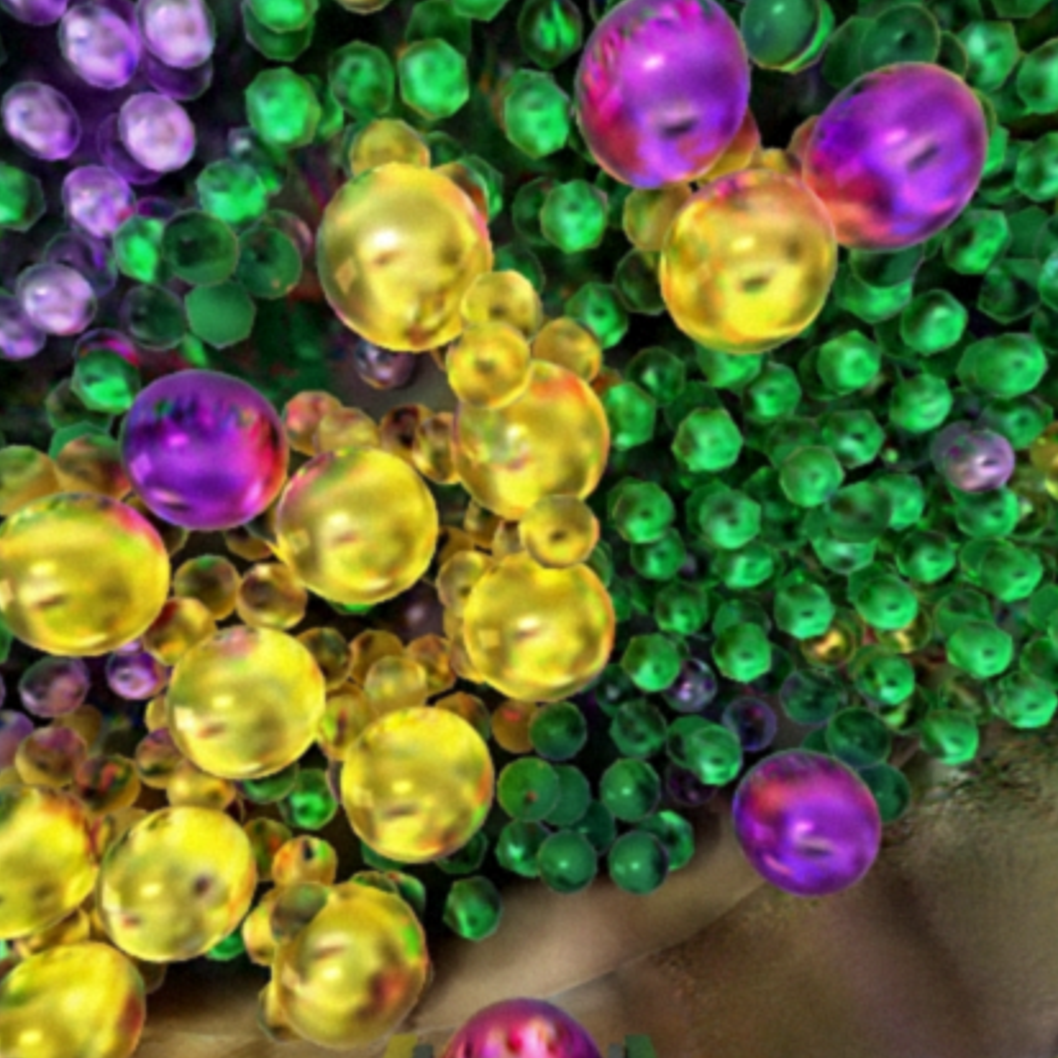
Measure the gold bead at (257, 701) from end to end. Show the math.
Real span: about 2.9 cm
Edges: (163, 701), (325, 701)
Apparent span = 325 - 163 = 162 px
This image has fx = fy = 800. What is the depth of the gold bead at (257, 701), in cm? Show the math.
Distance = focal length * real span / apparent span = 800 * 2.9 / 162 = 14.3 cm
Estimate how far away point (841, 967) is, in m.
0.17
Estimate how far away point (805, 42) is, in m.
0.14
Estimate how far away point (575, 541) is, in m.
0.14
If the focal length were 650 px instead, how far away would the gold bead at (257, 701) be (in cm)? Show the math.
Distance = focal length * real span / apparent span = 650 * 2.9 / 162 = 11.6 cm
